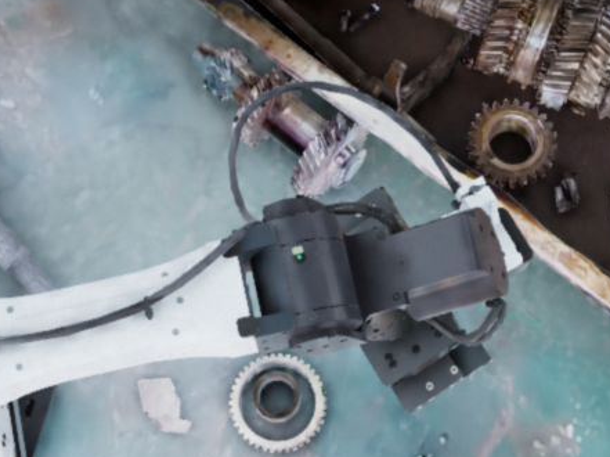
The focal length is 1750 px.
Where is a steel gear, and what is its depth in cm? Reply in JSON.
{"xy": [540, 129], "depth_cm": 149.2}
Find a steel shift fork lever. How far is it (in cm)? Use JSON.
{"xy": [414, 96], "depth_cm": 153.4}
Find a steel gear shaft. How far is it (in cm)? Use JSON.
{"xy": [589, 63], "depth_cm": 146.2}
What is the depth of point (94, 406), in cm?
146.4
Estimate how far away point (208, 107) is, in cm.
155.7
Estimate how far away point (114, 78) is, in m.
1.571
